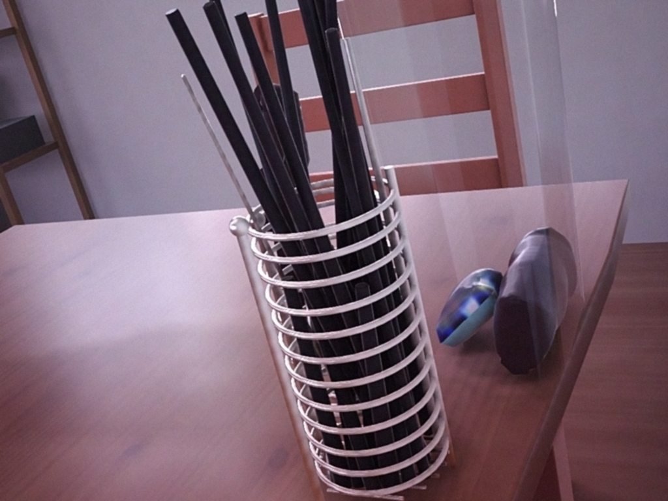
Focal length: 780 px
* **the spot at pixel (197, 72) camera depth:** 27 centimeters
* **the black chopstick @ (239, 144) camera range:** 29 centimeters
* **foreground pick, the spot at pixel (415, 430) vs the thin grey rod @ (202, 115):** the thin grey rod @ (202, 115)
